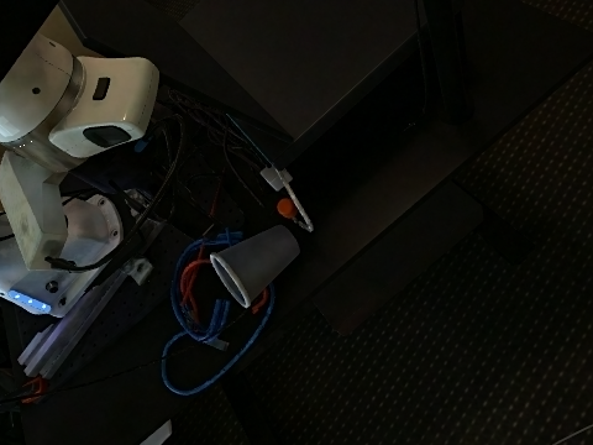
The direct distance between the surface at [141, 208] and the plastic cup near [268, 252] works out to 0.266 m.
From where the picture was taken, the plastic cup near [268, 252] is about 0.572 m away.
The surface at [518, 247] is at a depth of 1.083 m.
